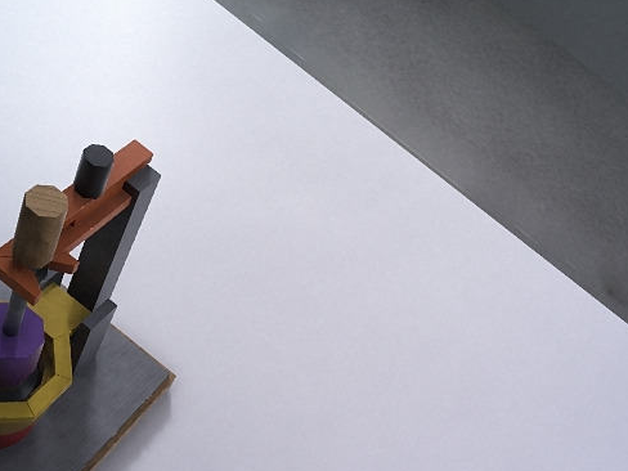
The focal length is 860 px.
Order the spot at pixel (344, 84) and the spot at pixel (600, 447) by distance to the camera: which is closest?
The spot at pixel (600, 447) is in front.
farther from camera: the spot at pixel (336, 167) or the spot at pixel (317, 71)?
I think the spot at pixel (317, 71).
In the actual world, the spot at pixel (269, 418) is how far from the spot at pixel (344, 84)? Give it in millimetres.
approx 1632 mm
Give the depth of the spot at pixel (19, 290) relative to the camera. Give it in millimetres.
Close to 421 mm.
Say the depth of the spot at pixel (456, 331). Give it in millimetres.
Looks like 778 mm.
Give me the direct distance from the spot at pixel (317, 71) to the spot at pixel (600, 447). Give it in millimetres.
1555 mm or so.
